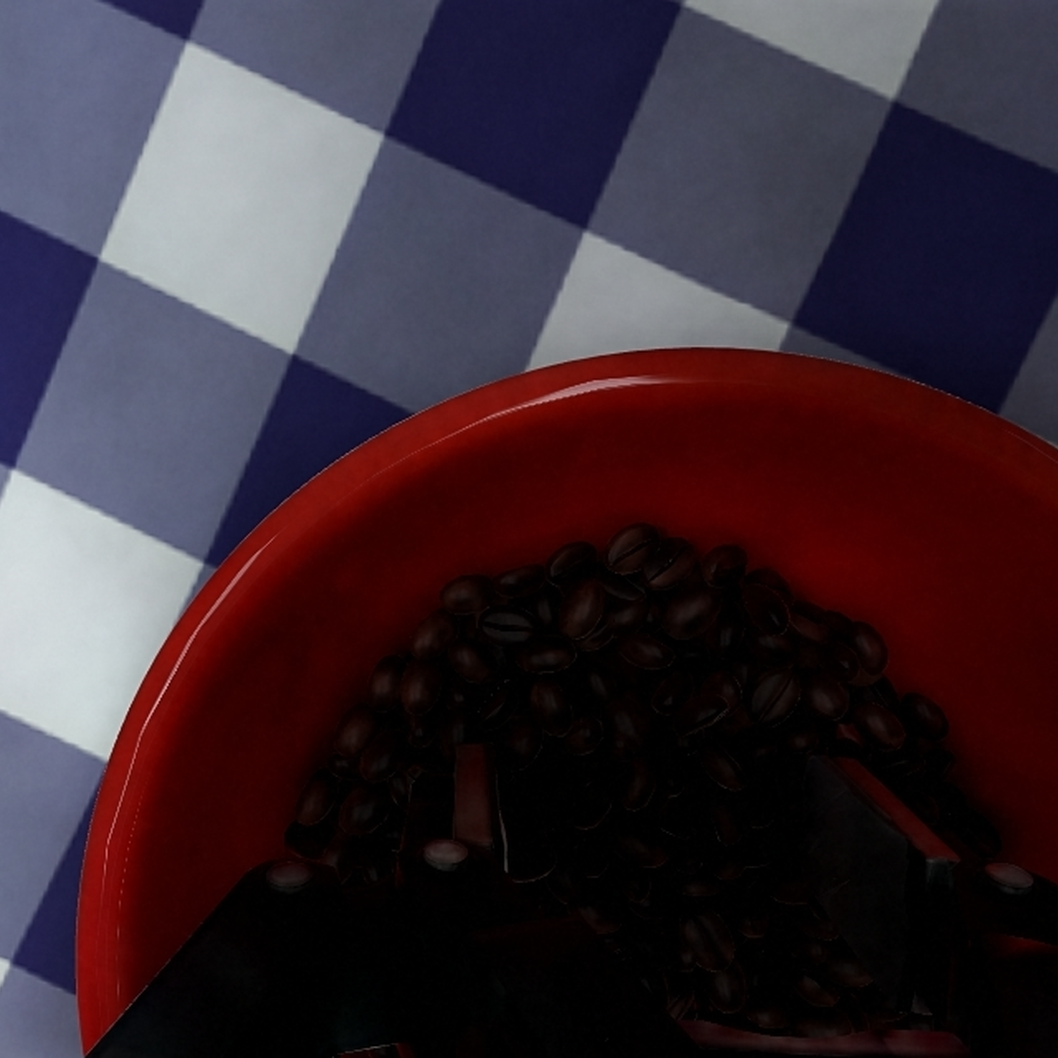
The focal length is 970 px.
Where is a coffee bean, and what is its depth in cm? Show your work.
Position in the image: (706, 924)
Endpoints: (686, 910), (728, 966)
Size in the image = √((728 - 686)² + (966 - 910)²) = 70 px
True size ≈ 1.1 cm
Depth = focal length · true size / size in the image = 970 · 1.1 / 70 = 15.2 cm
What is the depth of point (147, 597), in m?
0.18
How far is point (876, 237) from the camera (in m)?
0.17
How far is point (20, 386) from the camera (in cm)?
18.3
